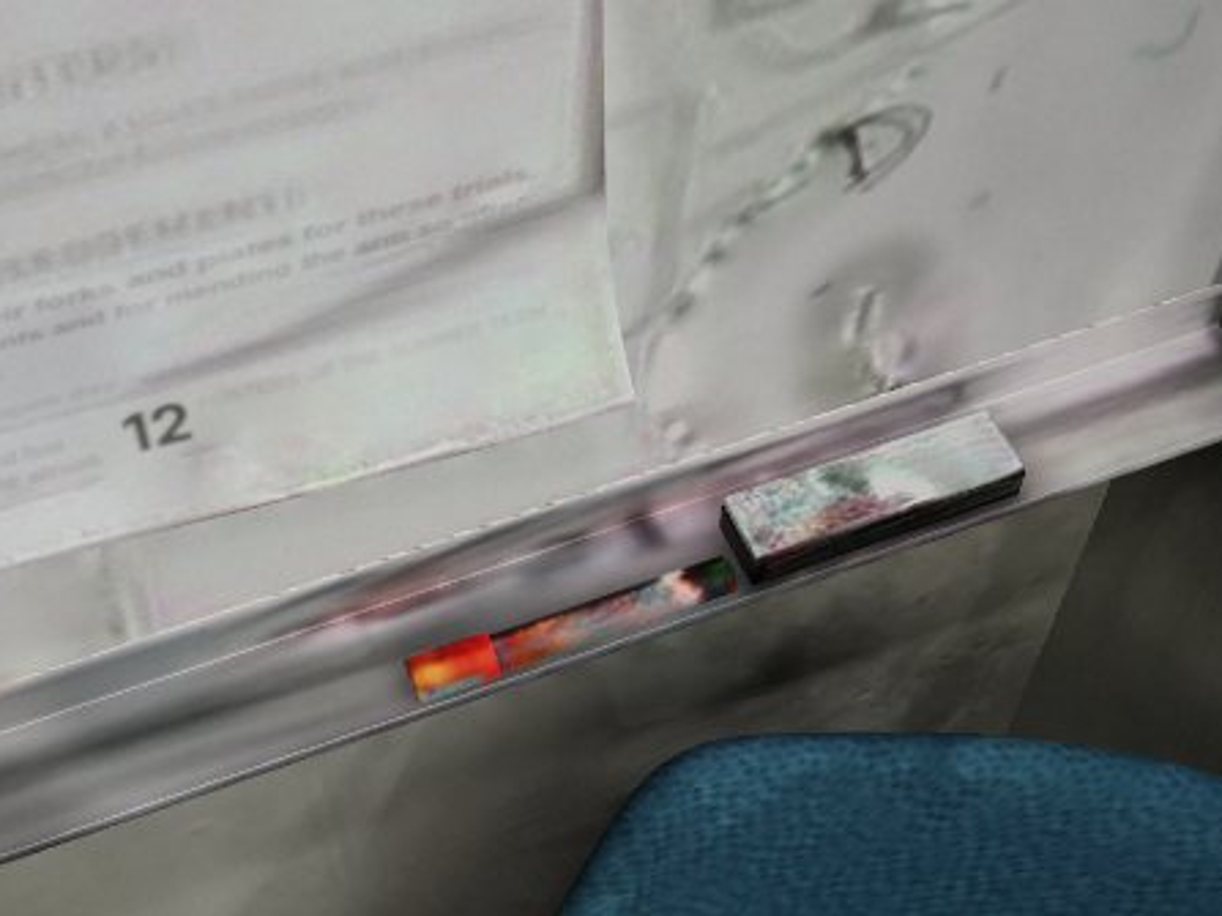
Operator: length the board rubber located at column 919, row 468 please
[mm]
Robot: 133
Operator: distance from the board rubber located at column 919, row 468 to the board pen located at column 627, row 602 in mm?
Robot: 141
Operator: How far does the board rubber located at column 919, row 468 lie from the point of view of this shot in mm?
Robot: 751
